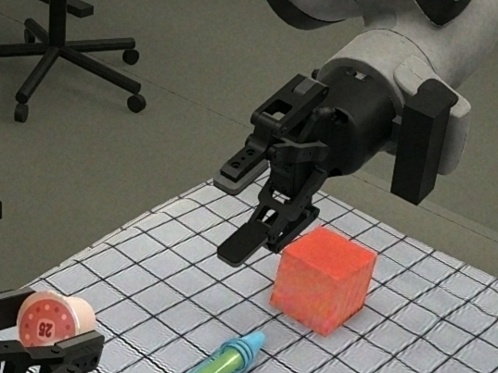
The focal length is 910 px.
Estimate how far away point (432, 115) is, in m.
0.649
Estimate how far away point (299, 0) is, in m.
0.774
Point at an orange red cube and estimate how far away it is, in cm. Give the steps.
Position in the image: (310, 277)
Opposite edges: (299, 322), (344, 237)
Apparent size = √((344 − 299)² + (322 − 237)²) = 96 px
Actual size ≈ 9.8 cm
Distance from the camera = focal length × actual size / apparent size = 910 × 9.8 / 96 = 92.9 cm
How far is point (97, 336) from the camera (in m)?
0.524
